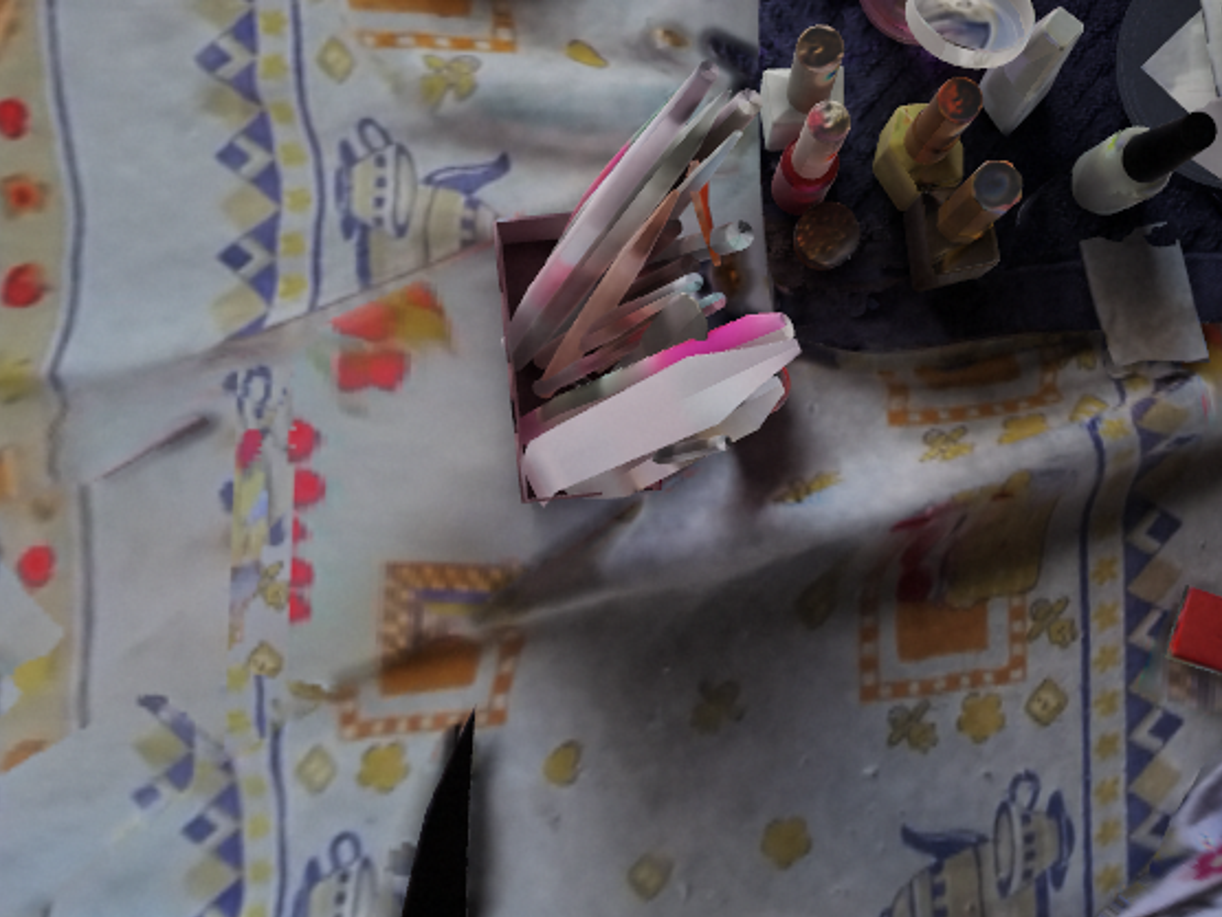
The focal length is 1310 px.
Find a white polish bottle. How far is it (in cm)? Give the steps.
Location: (1117, 192)
Endpoints: (1102, 143), (1131, 205)
Apparent span = √((1131 − 1102)² + (205 − 143)²) = 68 px
True span ≈ 2.6 cm
Distance = focal length × true span / apparent span = 1310 × 2.6 / 68 = 50.1 cm
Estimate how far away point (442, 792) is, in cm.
52.8
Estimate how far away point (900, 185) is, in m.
0.506
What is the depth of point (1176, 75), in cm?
52.1
